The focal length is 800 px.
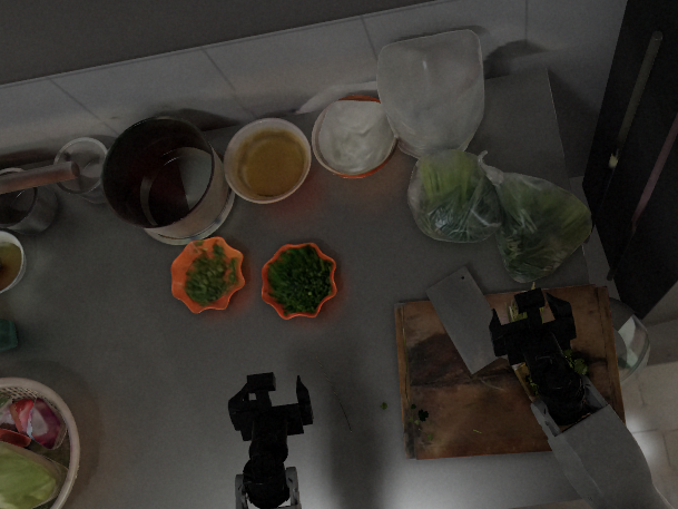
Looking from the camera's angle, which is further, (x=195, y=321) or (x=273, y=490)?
(x=195, y=321)

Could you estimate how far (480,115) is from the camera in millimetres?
1632

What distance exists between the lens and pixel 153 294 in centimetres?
175.3

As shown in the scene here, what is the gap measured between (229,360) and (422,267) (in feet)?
1.438

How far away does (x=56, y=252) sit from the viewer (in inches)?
71.94

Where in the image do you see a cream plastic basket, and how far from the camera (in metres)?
(68, 460), 1.699 metres

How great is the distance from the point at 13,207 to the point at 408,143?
2.989 ft

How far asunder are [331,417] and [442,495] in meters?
0.264

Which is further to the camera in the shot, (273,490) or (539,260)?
(539,260)

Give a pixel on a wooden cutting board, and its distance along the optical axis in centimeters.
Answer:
(443, 377), 155.1 centimeters

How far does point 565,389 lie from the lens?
1122 mm

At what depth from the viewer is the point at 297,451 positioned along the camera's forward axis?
63.21 inches

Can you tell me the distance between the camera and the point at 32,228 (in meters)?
1.816

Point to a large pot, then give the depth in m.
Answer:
[190,202], 1.783 m

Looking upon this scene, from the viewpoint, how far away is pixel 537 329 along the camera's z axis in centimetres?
121.5

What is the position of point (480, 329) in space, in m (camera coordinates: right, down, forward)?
(0.276, 0.146, 1.553)

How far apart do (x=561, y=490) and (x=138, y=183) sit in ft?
3.557

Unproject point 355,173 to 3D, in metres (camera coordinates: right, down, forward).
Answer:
(0.035, -0.166, 1.637)

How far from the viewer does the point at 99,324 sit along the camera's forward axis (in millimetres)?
1763
